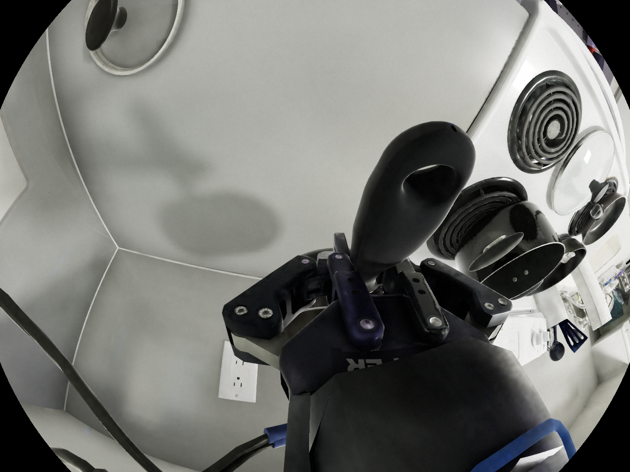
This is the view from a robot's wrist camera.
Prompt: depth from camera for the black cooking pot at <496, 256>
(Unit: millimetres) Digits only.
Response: 248

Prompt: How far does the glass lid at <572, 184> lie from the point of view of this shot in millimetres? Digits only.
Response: 242

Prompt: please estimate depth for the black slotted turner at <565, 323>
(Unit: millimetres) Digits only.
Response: 456

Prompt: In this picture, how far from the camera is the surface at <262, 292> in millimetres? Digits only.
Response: 94

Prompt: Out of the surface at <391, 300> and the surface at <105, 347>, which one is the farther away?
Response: surface at <105, 347>

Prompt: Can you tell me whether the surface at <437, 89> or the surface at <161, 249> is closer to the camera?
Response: surface at <437, 89>

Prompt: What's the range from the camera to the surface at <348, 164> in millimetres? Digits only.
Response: 291

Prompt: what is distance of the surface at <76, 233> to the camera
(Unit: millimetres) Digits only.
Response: 286

